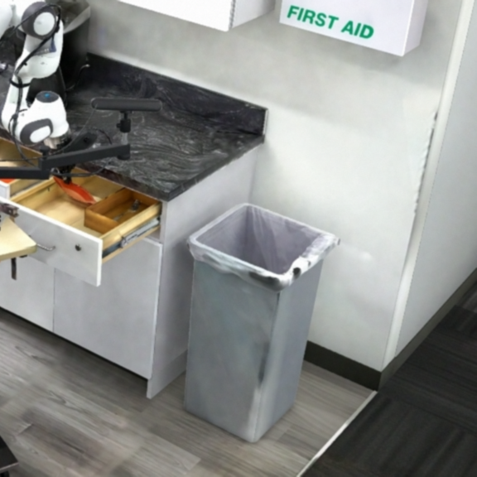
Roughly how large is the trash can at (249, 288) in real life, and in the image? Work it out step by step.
Actual size ~ 77.2 cm
Opposite edges: (211, 423), (272, 211)
Size in pixels = sqrt((272 - 211)**2 + (423 - 211)**2) = 221 px
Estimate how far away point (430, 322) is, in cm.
426.0
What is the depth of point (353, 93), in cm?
354.2
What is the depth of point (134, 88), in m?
4.062
